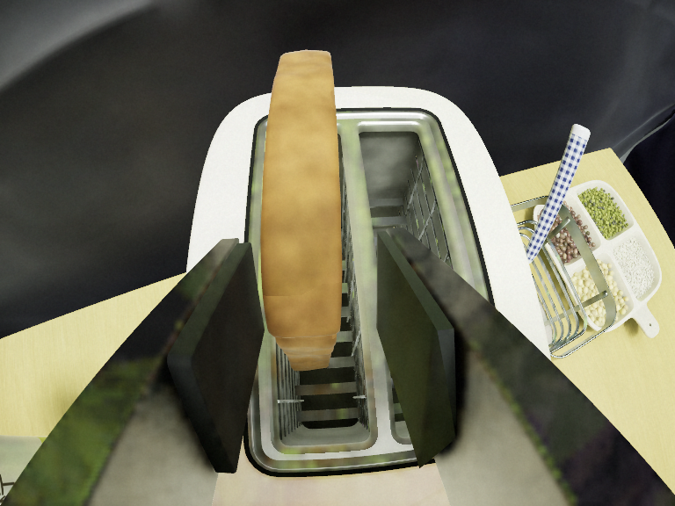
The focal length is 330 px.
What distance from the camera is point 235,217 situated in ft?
0.397

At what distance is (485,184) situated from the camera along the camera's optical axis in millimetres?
128

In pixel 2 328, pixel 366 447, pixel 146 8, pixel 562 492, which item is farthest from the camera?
pixel 2 328

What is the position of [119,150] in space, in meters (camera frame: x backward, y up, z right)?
(-0.264, 0.098, -0.210)

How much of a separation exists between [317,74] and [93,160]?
295 mm

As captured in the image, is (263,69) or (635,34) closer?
(263,69)

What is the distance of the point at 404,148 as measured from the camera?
166 millimetres

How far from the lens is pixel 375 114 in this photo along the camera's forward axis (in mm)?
146

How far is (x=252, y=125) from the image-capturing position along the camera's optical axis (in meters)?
0.141

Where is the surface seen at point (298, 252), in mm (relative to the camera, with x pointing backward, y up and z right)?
(-63, 0, -7)

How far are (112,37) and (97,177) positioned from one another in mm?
143

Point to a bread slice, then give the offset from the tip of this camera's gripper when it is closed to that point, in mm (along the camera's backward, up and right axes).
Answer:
(293,298), offset (11, -2, -4)

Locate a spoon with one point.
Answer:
(577, 141)

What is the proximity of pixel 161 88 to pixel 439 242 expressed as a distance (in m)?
0.261

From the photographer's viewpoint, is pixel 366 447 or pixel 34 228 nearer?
pixel 366 447

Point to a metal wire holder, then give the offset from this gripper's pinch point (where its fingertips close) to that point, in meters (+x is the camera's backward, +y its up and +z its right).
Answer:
[609,321], offset (-0.090, -0.038, 0.183)

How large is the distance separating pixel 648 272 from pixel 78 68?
0.603 meters

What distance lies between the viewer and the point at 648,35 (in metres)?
0.302

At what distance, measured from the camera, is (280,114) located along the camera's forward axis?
0.230ft

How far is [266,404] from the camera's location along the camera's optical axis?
3.75 inches
